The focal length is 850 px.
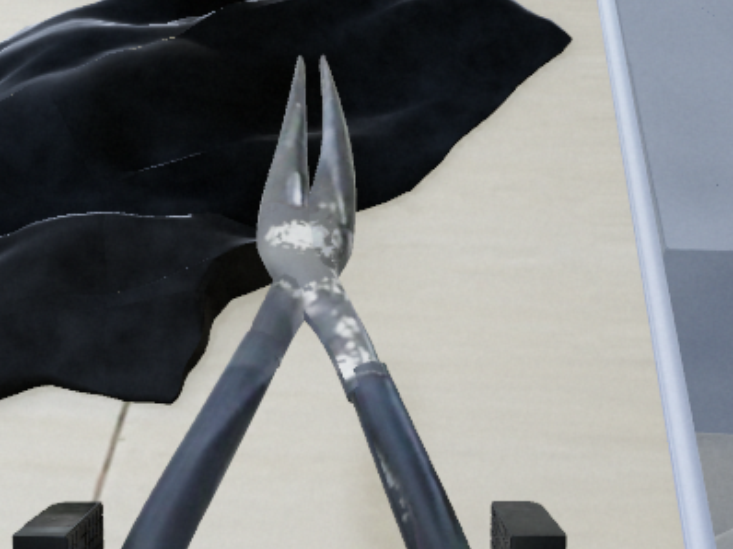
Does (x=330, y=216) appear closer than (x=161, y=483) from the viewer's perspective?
No

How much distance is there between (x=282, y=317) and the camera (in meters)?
0.162

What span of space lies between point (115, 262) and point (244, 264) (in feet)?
0.145

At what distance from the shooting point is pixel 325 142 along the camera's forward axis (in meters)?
0.196

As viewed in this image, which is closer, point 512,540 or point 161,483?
point 512,540

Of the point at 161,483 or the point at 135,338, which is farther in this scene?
the point at 135,338

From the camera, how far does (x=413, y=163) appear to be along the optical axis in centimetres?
34.1

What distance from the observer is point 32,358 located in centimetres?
27.8

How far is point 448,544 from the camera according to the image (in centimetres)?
13.2

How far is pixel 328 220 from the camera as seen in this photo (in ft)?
0.584

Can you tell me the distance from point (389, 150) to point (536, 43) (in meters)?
0.102

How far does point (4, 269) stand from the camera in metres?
0.289

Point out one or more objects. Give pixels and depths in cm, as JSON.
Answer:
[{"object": "needle nose pliers", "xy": [295, 216], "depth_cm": 17.8}]

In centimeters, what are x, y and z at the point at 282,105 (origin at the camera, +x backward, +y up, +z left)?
(-34.9, 6.8, 3.4)

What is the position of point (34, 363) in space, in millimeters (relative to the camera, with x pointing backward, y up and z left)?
(-276, -30, 110)

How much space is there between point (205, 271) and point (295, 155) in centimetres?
10.3

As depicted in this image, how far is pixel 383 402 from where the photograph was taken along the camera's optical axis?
0.487 ft

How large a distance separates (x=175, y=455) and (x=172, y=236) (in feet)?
0.522
